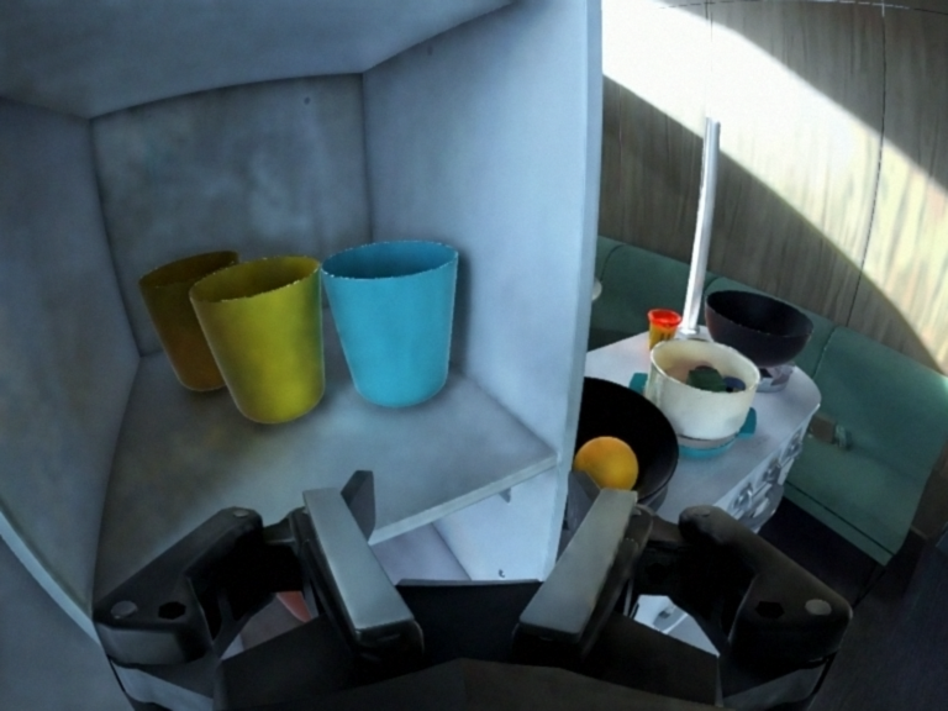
How much further along its pointing direction must the tool tip go to reach the level of the blue cup @ (409, 295)? (Unit: centimeters) Reply in plain English.
The approach depth from the fingertips to the blue cup @ (409, 295) is about 6.2 cm.
Does the cream pot @ (720, 416) lie on the left-hand or right-hand side of the gripper? Reply in plain English.
The side of the gripper that the cream pot @ (720, 416) is on is the right.
Which way, up or down in the wrist camera picture, should the jaws move so they point straight at the blue cup @ (409, 295)? Reply in plain English.
Seen from the hand camera, aiming at the blue cup @ (409, 295) calls for a shift up.
Approach-axis distance from fingertips to the teal ring @ (752, 415), please. (Unit: centimeters) Reply in plain English.
To be level with the teal ring @ (752, 415), the gripper must still advance 27.9 cm.
how much do we shift the wrist sideways to center the fingers on the teal ring @ (752, 415)
(Unit: centimeters) Reply in plain English.
The TCP must translate sideways to align with the teal ring @ (752, 415), by 31.7 cm right.
Alignment to the yellow cup @ (254, 317), two components please: lateral and vertical. (Unit: centimeters) Reply in plain English.
To line the gripper up with the yellow cup @ (254, 317), it should move 10.6 cm left and 6.4 cm up.
The yellow cup @ (254, 317) is how far from the camera? (Unit: centimeters) Reply in plain English.
The distance between the lens and the yellow cup @ (254, 317) is 20.2 cm.
in gripper frame, up/down to the spot at (414, 359)? (Unit: centimeters) Reply in plain English.
In the end effector frame, the vertical misalignment between the approach axis and the spot at (414, 359) is 4.0 cm up.
